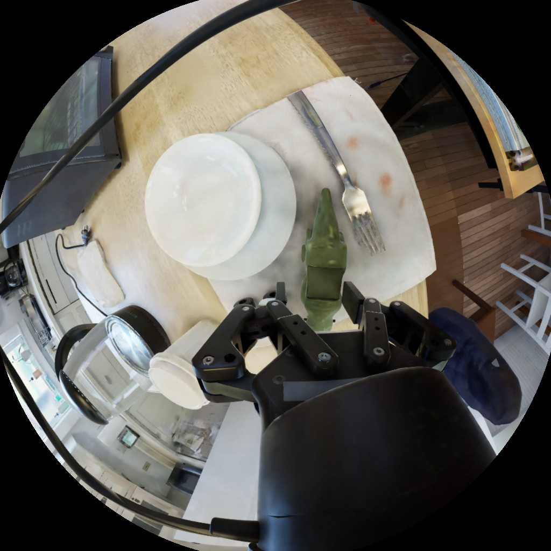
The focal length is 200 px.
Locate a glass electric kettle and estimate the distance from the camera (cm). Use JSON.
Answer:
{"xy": [122, 344], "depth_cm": 22.8}

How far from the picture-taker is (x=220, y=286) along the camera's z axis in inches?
10.07

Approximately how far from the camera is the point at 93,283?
298mm

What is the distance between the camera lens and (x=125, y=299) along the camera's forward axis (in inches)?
12.51

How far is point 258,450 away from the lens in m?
0.86

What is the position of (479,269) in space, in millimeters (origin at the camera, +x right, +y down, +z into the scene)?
(1534, -47, 912)

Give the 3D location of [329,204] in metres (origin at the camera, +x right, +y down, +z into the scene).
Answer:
(0.051, -0.067, 0.174)

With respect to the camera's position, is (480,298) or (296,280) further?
(480,298)

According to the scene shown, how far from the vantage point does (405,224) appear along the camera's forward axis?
7.23 inches

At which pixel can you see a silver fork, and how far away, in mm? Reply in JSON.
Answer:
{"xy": [359, 202], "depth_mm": 186}

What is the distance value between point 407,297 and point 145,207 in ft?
1.11

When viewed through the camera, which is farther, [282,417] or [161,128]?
[161,128]

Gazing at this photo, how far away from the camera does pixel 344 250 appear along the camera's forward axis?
0.16m

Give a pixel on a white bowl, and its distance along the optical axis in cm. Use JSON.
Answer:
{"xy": [218, 182], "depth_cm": 20.0}

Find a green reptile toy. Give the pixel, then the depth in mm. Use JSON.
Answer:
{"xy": [325, 244], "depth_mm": 166}

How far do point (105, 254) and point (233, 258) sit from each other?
29.7 centimetres

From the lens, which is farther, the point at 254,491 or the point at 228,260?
the point at 254,491

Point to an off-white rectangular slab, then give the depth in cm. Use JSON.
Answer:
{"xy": [90, 261], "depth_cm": 28.7}

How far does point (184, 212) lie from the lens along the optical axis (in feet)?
0.71

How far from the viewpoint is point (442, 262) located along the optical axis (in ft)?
3.21

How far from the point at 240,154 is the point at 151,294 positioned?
0.27 meters

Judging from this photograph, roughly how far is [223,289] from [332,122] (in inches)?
9.62
